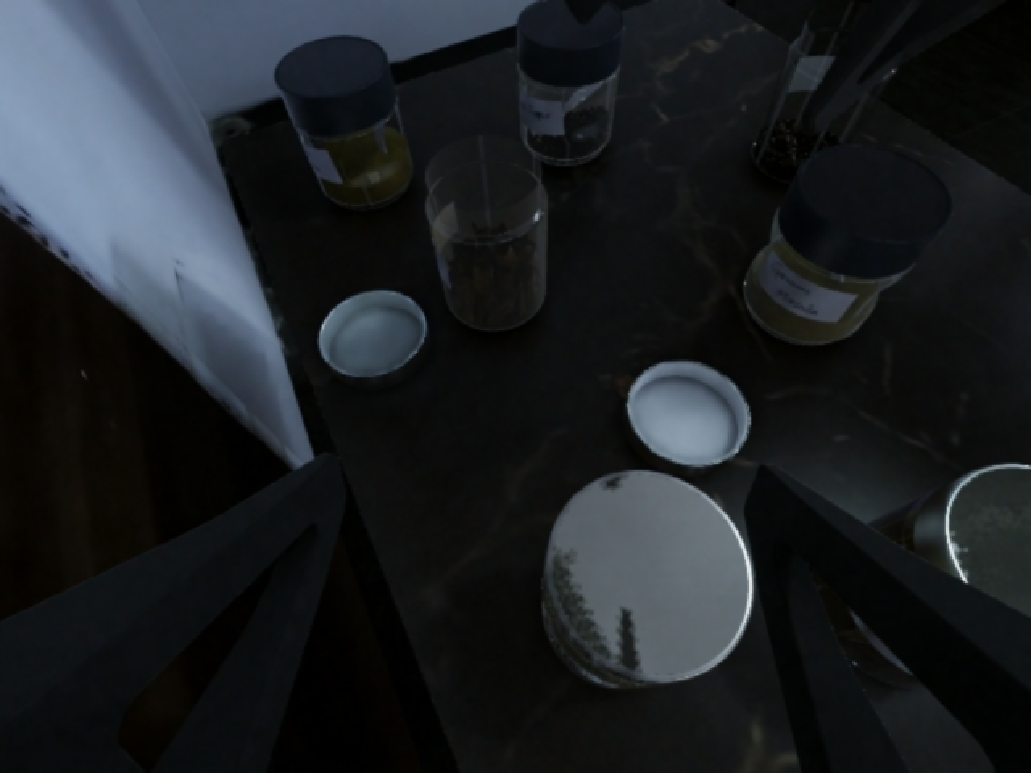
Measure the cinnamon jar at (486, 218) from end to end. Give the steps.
Physical size ≈ 13.1 cm
Endpoints: (486, 135), (486, 330)
Size in pixels = 330 − 135 = 195 px
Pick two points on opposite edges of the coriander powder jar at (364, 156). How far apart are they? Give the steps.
Physical size ≈ 8.3 cm
Endpoints: (312, 170), (408, 146)
Size in pixels = √((408 − 312)² + (170 − 146)²) = 99 px
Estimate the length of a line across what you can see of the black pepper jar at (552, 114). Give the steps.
Physical size ≈ 8.4 cm
Endpoints: (520, 114), (613, 115)
Size in pixels = √((613 − 520)² + (115 − 114)²) = 93 px
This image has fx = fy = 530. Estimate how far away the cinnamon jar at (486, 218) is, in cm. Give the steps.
Depth = focal length × physical size / size in pixels = 530 × 13.1 / 195 = 35.6 cm
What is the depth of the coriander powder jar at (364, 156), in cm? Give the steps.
Depth = focal length × physical size / size in pixels = 530 × 8.3 / 99 = 44.4 cm
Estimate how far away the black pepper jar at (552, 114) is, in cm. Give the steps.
Depth = focal length × physical size / size in pixels = 530 × 8.4 / 93 = 47.9 cm
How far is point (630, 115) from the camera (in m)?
0.530
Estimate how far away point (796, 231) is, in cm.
31.9
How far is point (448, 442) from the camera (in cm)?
35.4
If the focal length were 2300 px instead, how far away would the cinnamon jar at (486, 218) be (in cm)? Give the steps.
Depth = focal length × physical size / size in pixels = 2300 × 13.1 / 195 = 154.5 cm
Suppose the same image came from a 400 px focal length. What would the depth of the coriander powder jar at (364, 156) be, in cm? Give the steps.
Depth = focal length × physical size / size in pixels = 400 × 8.3 / 99 = 33.5 cm
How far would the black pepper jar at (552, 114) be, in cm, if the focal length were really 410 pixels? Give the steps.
Depth = focal length × physical size / size in pixels = 410 × 8.4 / 93 = 37.0 cm
